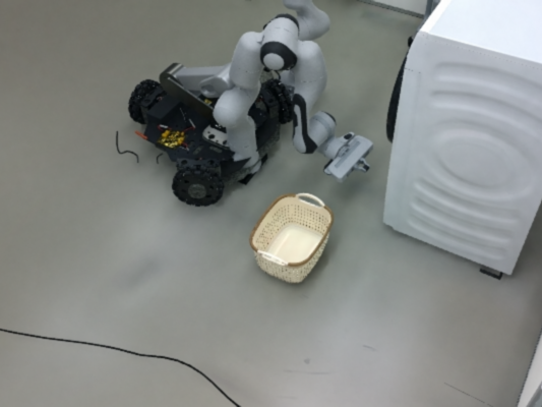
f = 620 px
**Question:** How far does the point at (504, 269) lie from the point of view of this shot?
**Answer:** around 2.12 m

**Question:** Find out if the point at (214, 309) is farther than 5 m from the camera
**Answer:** no

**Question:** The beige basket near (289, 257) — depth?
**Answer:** around 2.24 m

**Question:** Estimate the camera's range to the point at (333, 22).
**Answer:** around 3.23 m

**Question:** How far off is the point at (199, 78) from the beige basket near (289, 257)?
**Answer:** around 0.75 m

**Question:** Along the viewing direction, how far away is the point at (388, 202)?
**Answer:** around 2.20 m

